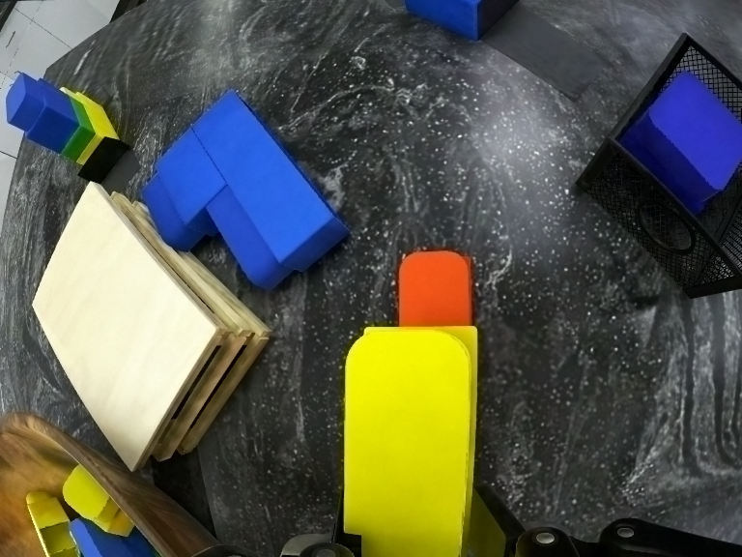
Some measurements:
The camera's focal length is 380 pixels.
Could you work out the full three-part move from my fingertips to the blue brick at (43,121)? Roughly is fine.

Left: 10 in, then up: 8 in, then forward: 3 in

Could you work out the full three-part move from my fingertips to the short blue brick at (173,188)? Roughly is fine.

Left: 6 in, then up: 6 in, then forward: 4 in

Could you work out the full three-part move from my fingertips to the blue toy brick at (285,234)? Roughly is fine.

Left: 2 in, then up: 4 in, then forward: 3 in

